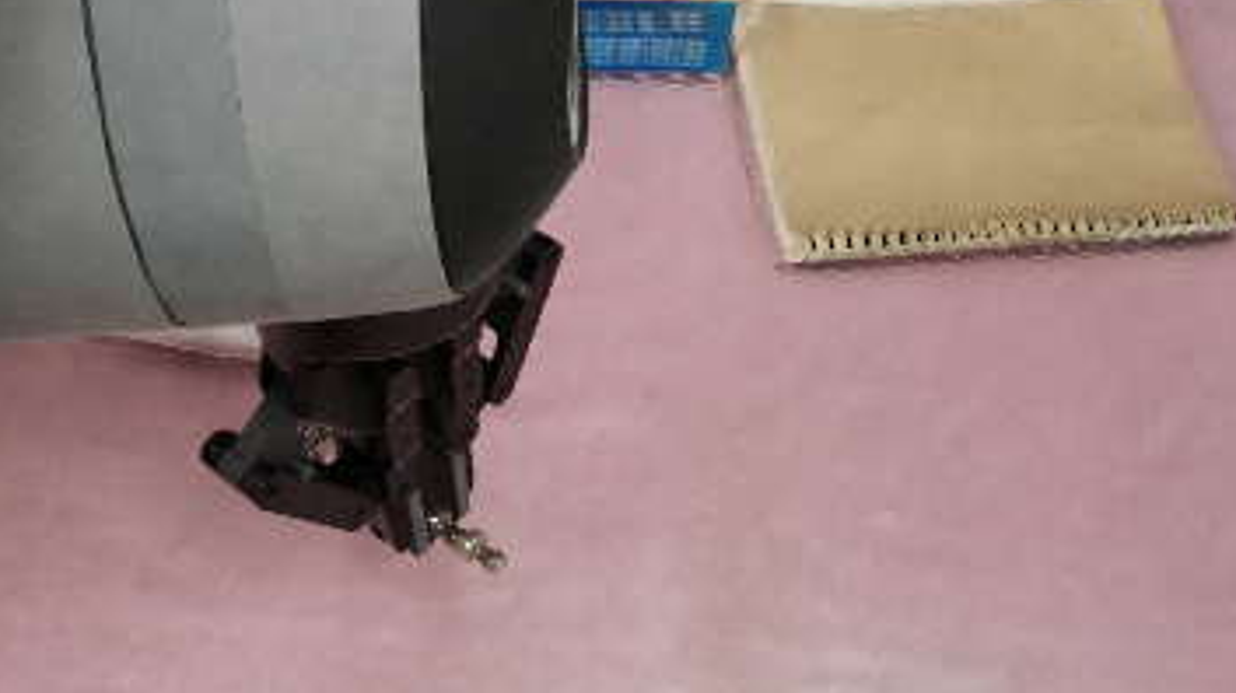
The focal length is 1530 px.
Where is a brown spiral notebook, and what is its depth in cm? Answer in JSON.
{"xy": [943, 159], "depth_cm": 69.3}
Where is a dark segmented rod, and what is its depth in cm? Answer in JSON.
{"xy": [456, 537], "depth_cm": 50.9}
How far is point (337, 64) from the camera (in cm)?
21.2
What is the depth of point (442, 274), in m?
0.240
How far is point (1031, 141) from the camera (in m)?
0.703
